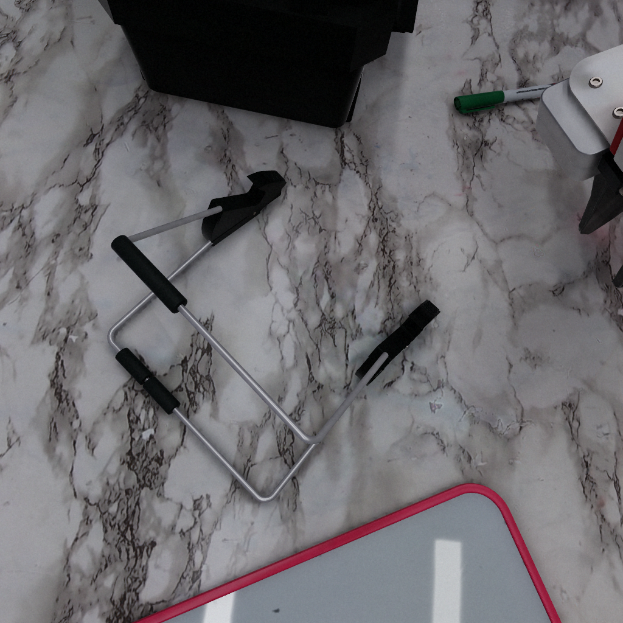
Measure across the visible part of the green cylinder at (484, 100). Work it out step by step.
Actual size ≈ 4.2 cm
Edges: (455, 105), (504, 98)
Size in the image = √((504 - 455)² + (105 - 98)²) = 49 px
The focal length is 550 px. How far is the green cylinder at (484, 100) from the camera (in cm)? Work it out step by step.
Depth = focal length · actual size / size in the image = 550 · 4.2 / 49 = 47.1 cm
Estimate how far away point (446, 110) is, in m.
0.470
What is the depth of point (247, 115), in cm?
45.4
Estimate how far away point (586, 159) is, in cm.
24.2
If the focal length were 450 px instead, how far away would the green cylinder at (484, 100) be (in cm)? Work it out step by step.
Depth = focal length · actual size / size in the image = 450 · 4.2 / 49 = 38.6 cm
